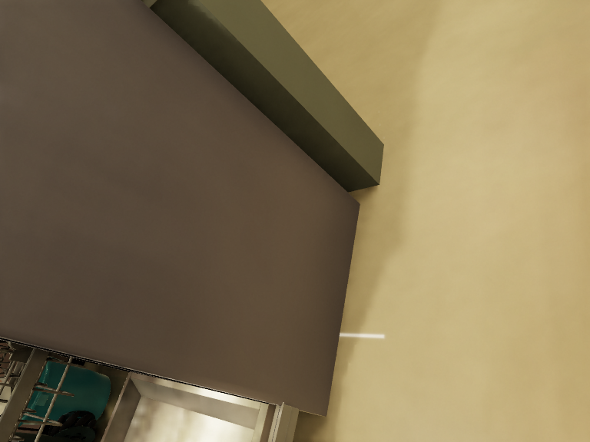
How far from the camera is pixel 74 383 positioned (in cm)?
131.8

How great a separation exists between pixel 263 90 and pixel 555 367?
0.71 metres

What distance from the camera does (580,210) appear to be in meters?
0.69

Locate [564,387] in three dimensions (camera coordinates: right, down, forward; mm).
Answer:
(411, 254, 598)

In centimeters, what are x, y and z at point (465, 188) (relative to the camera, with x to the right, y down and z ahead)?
(37.5, -7.2, 86.2)

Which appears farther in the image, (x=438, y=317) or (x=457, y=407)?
(x=438, y=317)

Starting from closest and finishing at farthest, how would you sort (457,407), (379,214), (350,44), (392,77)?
(457,407) → (379,214) → (392,77) → (350,44)

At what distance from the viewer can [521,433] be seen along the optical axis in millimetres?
606

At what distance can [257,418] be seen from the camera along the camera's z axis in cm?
73.0

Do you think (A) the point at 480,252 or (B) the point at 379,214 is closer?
(A) the point at 480,252

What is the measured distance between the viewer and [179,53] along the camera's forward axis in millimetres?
662

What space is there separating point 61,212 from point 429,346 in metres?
0.66

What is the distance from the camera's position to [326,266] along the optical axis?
0.89 metres

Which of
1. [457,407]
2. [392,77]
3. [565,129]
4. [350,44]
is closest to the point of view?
[457,407]

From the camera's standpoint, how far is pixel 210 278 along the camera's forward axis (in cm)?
64.5

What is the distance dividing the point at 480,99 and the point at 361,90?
0.42 meters

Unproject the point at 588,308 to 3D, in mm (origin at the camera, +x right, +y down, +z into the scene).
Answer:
(466, 140, 623)

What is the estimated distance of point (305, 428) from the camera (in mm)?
846

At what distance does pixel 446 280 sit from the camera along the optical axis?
0.79 metres

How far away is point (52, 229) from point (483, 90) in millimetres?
949

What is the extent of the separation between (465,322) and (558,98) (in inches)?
20.06

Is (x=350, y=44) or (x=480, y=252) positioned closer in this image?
(x=480, y=252)

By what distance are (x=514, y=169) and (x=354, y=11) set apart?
103.0 centimetres
